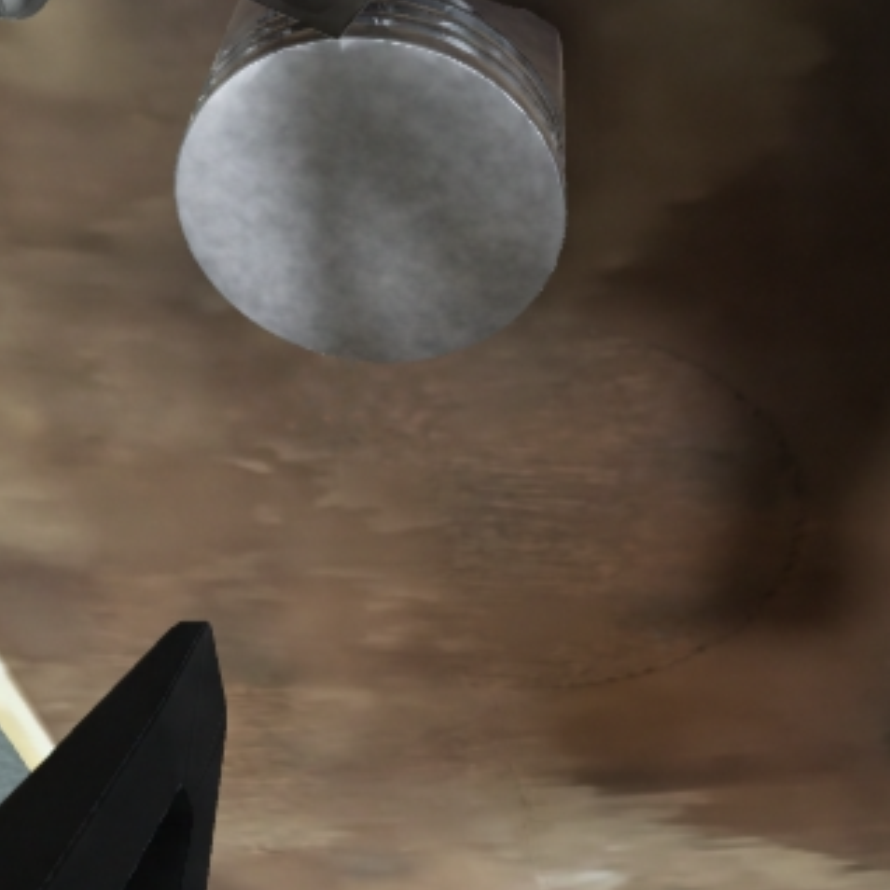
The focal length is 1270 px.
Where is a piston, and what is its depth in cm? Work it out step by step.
Pixel: (300, 183)
Edge pixels: (176, 156), (565, 156)
Apparent size = 565 − 176 = 389 px
True size ≈ 4.9 cm
Distance from the camera = focal length × true size / apparent size = 1270 × 4.9 / 389 = 16.0 cm
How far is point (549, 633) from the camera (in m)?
0.29
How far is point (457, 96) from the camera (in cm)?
15.4
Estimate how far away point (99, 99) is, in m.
0.20
